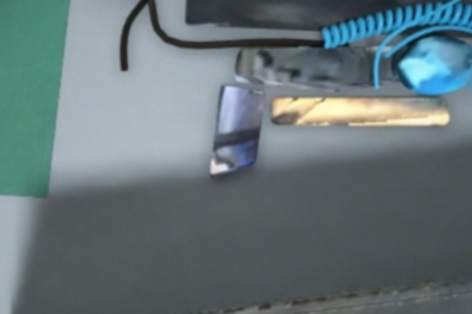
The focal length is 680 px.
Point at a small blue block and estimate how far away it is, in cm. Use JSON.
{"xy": [242, 122], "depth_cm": 41.1}
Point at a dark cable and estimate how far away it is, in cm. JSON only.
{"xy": [208, 44], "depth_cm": 43.0}
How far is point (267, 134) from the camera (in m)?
0.417
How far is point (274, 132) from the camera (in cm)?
41.7
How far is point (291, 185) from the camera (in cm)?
40.5
